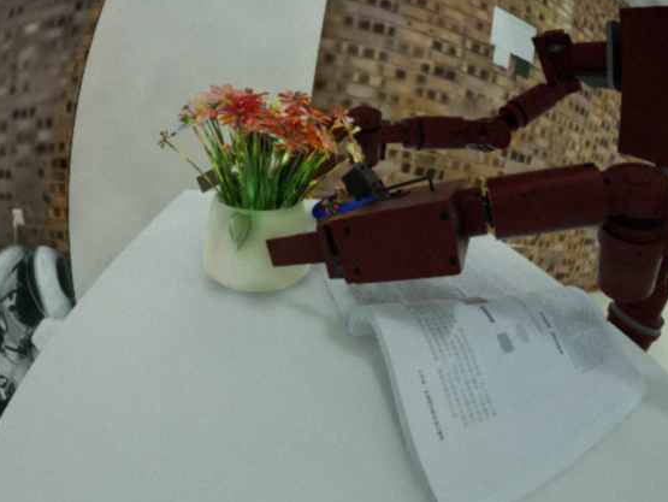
Question: Tell me how far it is between the spot at pixel (524, 173) and the cream flower pot @ (235, 231). [centimetres]
Answer: 22.7

Question: If you stretched a string from the spot at pixel (415, 232) straight to the spot at pixel (459, 435), how long would it be? [centimetres]
Answer: 11.9

Question: Along the viewing direction, how far away is the cream flower pot @ (235, 231)? [centimetres]
Answer: 25.3

Question: What distance separates the spot at pixel (459, 435) from the camera? [centimetres]
Answer: 14.7

